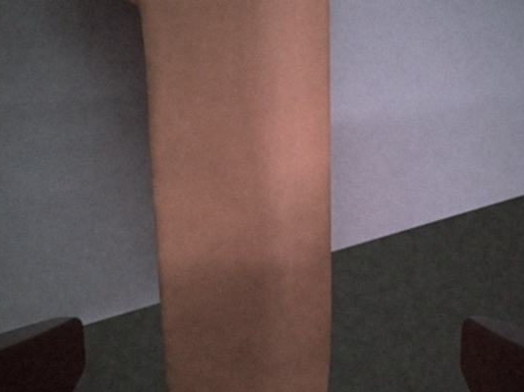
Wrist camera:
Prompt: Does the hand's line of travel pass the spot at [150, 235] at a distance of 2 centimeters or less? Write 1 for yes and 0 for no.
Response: 0

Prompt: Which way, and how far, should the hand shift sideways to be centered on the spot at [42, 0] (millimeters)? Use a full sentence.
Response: Measured left/right from the fingertips, the spot at [42, 0] sits 80 millimeters to the left.

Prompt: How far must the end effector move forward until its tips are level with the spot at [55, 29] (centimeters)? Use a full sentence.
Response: Projected onto the approach axis, the distance from the fingertips to the spot at [55, 29] comes to 7.1 centimeters.

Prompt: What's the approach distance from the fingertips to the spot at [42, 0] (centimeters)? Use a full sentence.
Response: In the gripper's forward direction, the gap from the tips to the spot at [42, 0] measures 7.3 centimeters.

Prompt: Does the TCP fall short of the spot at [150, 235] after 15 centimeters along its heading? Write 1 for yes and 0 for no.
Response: 0

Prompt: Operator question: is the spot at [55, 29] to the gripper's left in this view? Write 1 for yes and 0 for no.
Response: 1

